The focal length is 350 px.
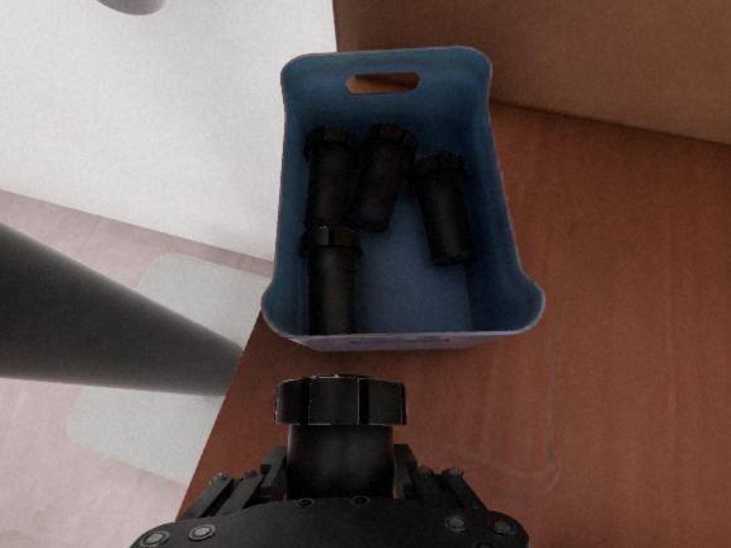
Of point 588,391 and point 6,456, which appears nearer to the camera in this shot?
point 588,391

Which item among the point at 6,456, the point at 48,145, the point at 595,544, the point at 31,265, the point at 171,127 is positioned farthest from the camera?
the point at 6,456

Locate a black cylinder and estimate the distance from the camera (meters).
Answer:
[376, 169], 0.316 meters

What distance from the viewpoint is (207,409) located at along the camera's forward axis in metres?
0.752

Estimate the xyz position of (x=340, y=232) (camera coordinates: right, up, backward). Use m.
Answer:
(-0.021, 0.034, -0.282)

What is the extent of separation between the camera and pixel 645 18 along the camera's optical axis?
302mm

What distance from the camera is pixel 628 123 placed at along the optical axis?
0.391 metres

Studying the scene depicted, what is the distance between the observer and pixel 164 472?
2.325ft

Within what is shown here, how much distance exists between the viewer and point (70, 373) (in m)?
0.353

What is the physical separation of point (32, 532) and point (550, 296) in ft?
4.421

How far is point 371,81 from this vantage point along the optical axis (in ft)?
1.390

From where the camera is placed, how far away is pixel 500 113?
1.321ft

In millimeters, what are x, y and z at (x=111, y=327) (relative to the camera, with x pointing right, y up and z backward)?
(-276, -58, -367)

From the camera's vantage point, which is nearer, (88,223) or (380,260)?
(380,260)

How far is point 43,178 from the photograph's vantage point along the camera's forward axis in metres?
1.038

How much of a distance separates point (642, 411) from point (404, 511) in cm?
29.4

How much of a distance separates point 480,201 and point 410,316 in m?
0.116

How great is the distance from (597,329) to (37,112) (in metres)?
1.035
